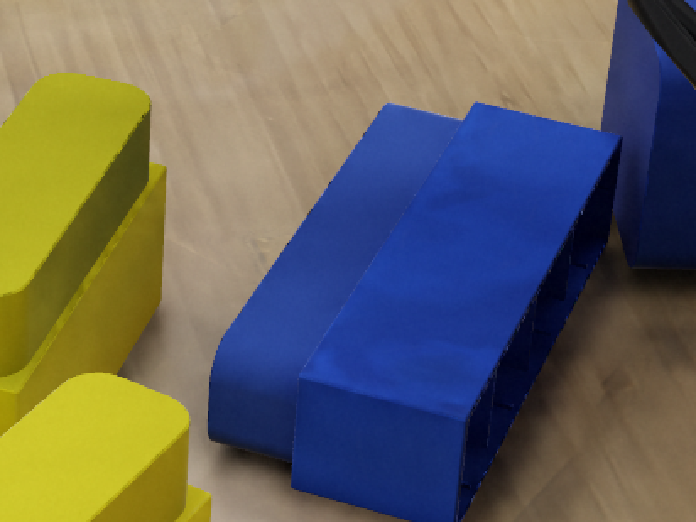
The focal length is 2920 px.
Pixel (169, 12) and pixel (232, 460) differ in depth, and the closer of them is pixel (232, 460).
Measured from the camera, pixel (543, 244) is 26.3 inches away.
The z-distance from the camera to the large blue block at (456, 222) is 26.5 inches.
Going straight from the large blue block at (456, 222) to pixel (232, 460) covers 3.1 inches.
The camera is separated from pixel (5, 303) by 23.2 inches.
